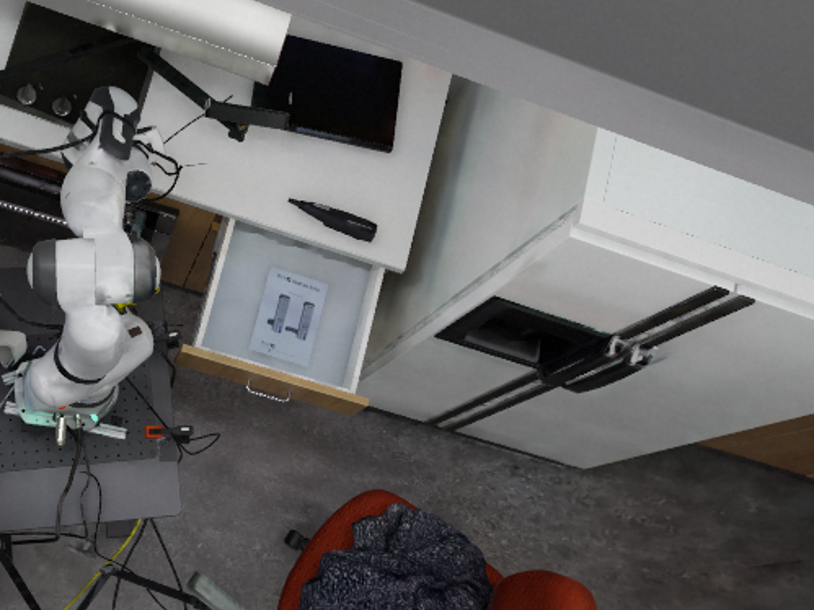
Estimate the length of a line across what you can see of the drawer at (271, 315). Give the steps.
True span ≈ 40.4 cm
Endpoints: (204, 293), (366, 346)
Apparent span = √((366 − 204)² + (346 − 293)²) = 170 px
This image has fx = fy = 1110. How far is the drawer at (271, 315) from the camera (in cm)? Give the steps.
Depth = focal length × true span ÷ apparent span = 1110 × 40.4 ÷ 170 = 263.8 cm
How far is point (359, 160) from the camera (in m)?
2.633
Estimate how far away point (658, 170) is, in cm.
187.8
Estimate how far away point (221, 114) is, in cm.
228.0
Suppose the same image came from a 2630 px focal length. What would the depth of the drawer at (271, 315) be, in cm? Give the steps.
Depth = focal length × true span ÷ apparent span = 2630 × 40.4 ÷ 170 = 625.0 cm
